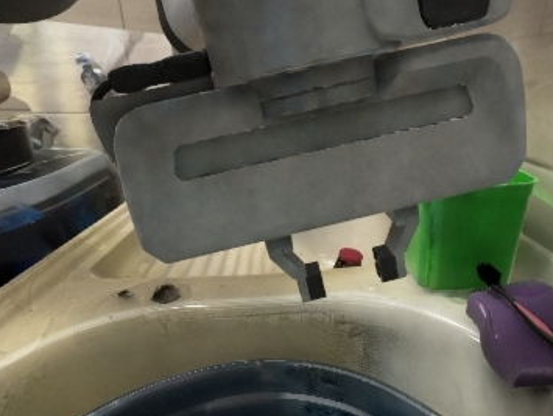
Which is closer to where the photo was taken from, the purple sponge at <514, 345> or the spot at <112, 175>? the purple sponge at <514, 345>
How much distance separates the camera from the spot at <150, 126>? Roughly is fine. 18 cm
The spot at <415, 0> and the spot at <496, 313>: how much farther off is the second one? Roughly is fine. 15 cm
Of the two, the spot at <203, 377> and the spot at <351, 131>, which one is farther back? the spot at <203, 377>
Give an estimate of the distance between the spot at <203, 377> and the spot at <237, 21>. Roughly is fine. 30 cm
Find the distance between the spot at <237, 21> and the camera. Roughly is fine. 15 cm
